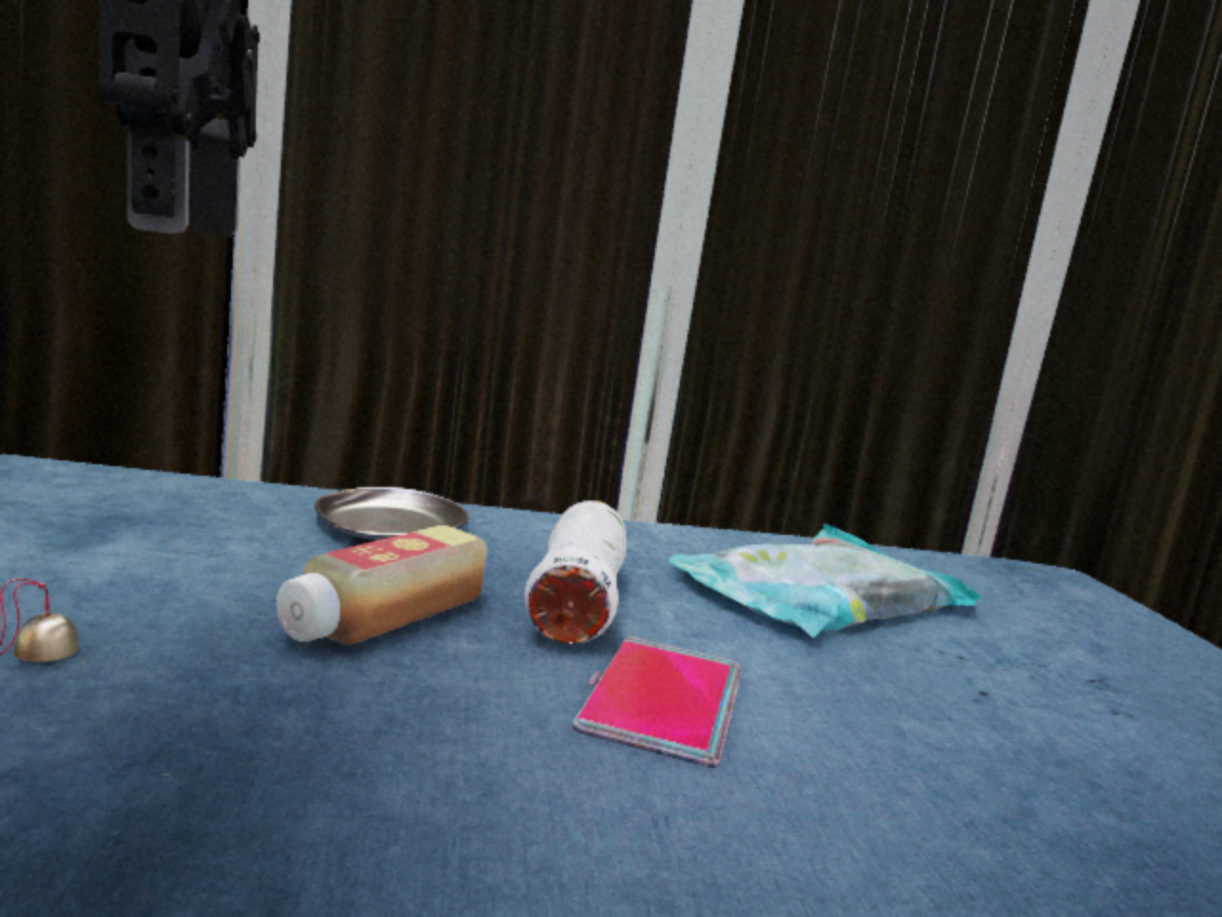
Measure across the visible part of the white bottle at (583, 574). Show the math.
Actual size ≈ 5.3 cm
Endpoints: (545, 556), (616, 590)
Size in the image = √((616 - 545)² + (590 - 556)²) = 79 px
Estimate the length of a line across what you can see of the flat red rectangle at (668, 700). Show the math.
Actual size ≈ 8.1 cm
Endpoints: (598, 683), (730, 716)
Size in the image = √((730 - 598)² + (716 - 683)²) = 136 px
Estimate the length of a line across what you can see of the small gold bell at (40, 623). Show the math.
Actual size ≈ 4.1 cm
Endpoints: (40, 583), (40, 660)
Size in the image = 660 - 583 = 77 px
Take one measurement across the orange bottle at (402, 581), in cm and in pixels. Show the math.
Actual size ≈ 5.8 cm
Endpoints: (388, 539), (415, 620)
Size in the image = √((415 - 388)² + (620 - 539)²) = 85 px
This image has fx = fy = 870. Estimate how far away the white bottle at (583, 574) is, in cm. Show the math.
Depth = focal length × actual size / size in the image = 870 × 5.3 / 79 = 58.4 cm
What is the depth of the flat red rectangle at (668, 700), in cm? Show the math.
Depth = focal length × actual size / size in the image = 870 × 8.1 / 136 = 51.8 cm
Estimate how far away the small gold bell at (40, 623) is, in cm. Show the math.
Depth = focal length × actual size / size in the image = 870 × 4.1 / 77 = 46.3 cm
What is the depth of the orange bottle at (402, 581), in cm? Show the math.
Depth = focal length × actual size / size in the image = 870 × 5.8 / 85 = 59.4 cm
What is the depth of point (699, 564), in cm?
73.5
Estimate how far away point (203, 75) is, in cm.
35.2
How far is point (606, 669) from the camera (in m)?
0.544
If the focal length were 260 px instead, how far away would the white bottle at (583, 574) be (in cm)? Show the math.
Depth = focal length × actual size / size in the image = 260 × 5.3 / 79 = 17.4 cm
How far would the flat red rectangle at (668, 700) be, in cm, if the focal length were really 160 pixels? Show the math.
Depth = focal length × actual size / size in the image = 160 × 8.1 / 136 = 9.5 cm
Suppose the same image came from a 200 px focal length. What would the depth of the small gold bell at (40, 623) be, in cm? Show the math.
Depth = focal length × actual size / size in the image = 200 × 4.1 / 77 = 10.6 cm
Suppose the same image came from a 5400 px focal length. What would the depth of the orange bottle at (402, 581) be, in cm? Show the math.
Depth = focal length × actual size / size in the image = 5400 × 5.8 / 85 = 368.5 cm
